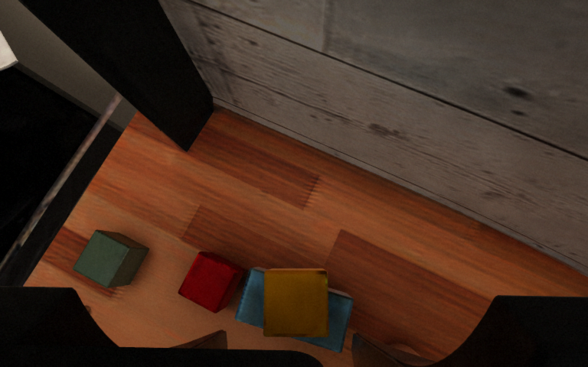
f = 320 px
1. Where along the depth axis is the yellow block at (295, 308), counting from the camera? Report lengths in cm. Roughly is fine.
15 centimetres
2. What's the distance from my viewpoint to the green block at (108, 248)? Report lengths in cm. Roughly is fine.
22 centimetres
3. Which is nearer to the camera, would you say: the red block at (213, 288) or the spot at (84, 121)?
the red block at (213, 288)
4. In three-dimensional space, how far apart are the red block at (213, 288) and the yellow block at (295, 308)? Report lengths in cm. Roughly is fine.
8 centimetres
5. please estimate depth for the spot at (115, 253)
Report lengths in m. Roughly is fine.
0.22 metres
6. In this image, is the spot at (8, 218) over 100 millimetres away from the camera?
yes
